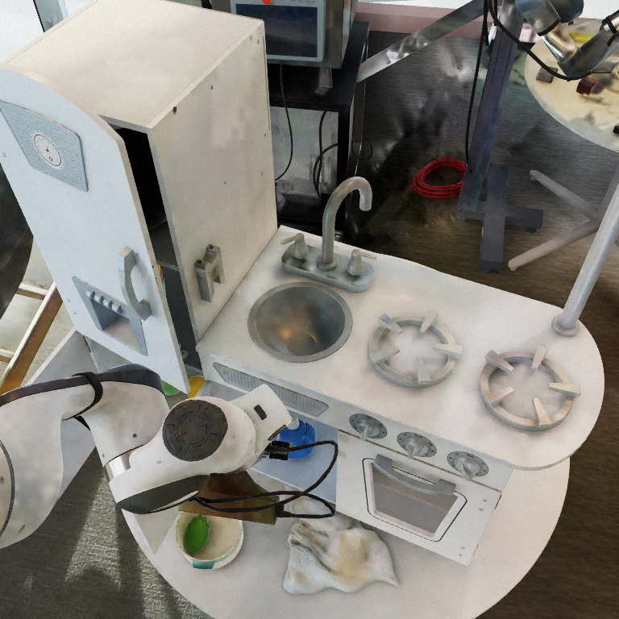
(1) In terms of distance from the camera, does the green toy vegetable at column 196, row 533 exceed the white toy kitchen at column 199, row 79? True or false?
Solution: true
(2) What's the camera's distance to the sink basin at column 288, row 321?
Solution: ~108.6 cm
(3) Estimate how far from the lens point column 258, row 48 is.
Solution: ~88.3 cm
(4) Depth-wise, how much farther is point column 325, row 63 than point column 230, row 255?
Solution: ~125.4 cm
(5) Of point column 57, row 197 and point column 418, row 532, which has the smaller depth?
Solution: point column 57, row 197
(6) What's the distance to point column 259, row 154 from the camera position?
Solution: ~99.0 cm
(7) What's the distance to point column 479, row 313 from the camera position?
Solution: ~102.7 cm
